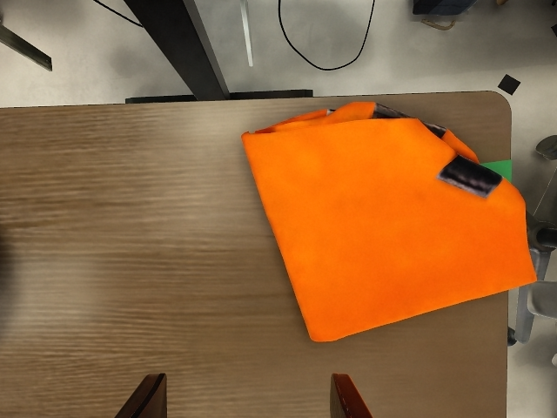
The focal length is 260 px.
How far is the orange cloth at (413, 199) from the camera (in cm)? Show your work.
Real span ≈ 15.0 cm
Opposite edges: (276, 239), (500, 174)
Span in the image = √((500 − 276)² + (239 − 174)²) = 233 px
Distance from the camera = focal length × real span / span in the image = 260 × 15.0 / 233 = 16.7 cm
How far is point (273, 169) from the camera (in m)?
0.174
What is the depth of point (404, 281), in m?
0.175
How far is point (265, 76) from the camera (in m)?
0.860
